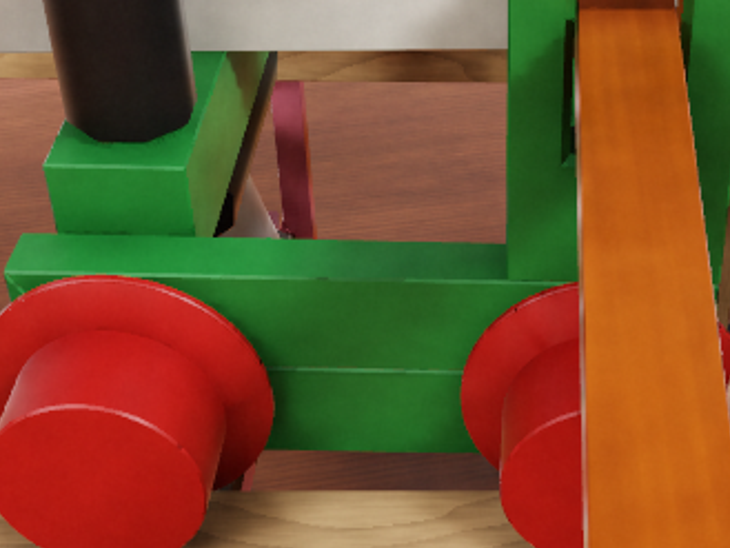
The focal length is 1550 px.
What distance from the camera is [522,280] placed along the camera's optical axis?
0.568ft

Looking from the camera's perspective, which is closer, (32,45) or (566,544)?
(566,544)

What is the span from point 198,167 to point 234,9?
2.4 cm

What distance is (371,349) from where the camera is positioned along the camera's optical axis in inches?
7.11

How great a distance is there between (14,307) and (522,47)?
64 mm

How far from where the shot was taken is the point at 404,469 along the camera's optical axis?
0.339 meters

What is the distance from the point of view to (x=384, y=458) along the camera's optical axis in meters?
0.343

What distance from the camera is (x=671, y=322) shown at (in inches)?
4.43

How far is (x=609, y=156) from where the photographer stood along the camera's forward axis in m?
0.132

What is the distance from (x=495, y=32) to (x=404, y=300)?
0.041m

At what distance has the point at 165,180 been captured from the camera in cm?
18.0

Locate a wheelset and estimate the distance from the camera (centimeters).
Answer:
(103, 482), 17.2 centimeters

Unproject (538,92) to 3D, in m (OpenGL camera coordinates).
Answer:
(0.018, 0.019, -0.159)

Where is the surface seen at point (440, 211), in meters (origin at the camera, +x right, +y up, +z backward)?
(0.020, 0.017, -0.423)

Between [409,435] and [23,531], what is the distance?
45 mm

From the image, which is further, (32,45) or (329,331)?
(32,45)

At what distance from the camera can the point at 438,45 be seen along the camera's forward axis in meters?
0.199
